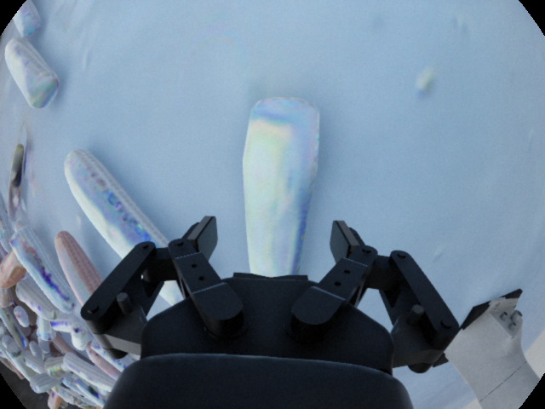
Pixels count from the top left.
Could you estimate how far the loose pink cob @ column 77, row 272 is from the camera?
Approx. 0.170 m.
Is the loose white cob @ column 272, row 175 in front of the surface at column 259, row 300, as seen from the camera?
No.
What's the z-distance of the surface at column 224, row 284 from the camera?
Approx. 0.068 m.
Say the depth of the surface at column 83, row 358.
Approx. 0.296 m.
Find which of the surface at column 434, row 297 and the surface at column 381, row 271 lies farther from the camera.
The surface at column 381, row 271.
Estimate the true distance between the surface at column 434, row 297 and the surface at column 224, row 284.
Approx. 0.081 m.
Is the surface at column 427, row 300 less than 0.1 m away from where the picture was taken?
Yes.
